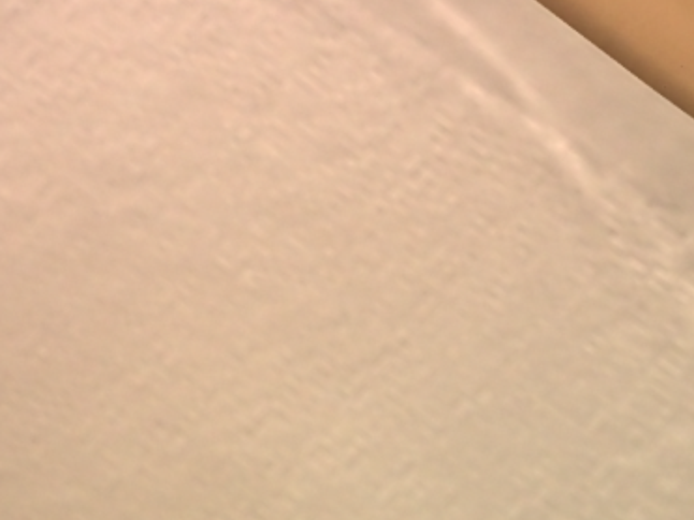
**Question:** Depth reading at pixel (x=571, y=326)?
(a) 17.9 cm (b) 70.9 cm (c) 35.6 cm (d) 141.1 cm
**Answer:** (b)

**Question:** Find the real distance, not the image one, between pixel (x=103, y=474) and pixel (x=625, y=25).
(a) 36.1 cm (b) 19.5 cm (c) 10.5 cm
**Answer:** (c)

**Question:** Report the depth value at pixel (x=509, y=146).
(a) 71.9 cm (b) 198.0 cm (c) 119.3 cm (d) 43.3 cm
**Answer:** (a)

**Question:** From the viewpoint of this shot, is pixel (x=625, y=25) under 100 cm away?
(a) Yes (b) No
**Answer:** (a)

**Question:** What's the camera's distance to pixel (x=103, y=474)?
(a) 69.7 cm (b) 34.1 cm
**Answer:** (a)

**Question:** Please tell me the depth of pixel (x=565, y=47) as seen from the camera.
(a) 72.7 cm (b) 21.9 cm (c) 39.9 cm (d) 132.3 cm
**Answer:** (a)

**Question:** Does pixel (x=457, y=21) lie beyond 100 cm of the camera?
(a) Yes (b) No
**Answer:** (b)

